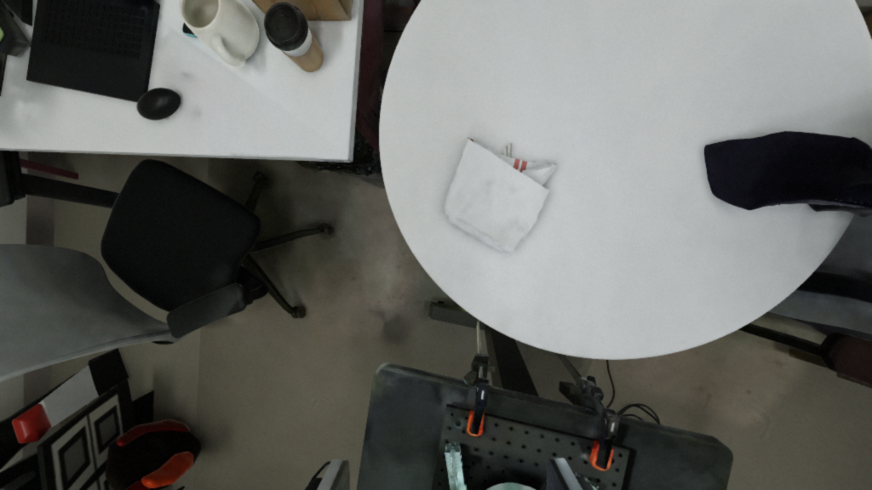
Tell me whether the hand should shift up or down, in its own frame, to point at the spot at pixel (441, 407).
down
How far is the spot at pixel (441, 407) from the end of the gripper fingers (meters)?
0.433 metres
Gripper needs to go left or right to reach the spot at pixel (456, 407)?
right
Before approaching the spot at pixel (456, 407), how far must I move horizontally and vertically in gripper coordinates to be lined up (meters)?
right: 0.031 metres; down: 0.180 metres
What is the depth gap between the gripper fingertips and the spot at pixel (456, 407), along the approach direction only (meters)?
0.385 metres
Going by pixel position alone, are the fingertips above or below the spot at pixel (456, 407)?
below
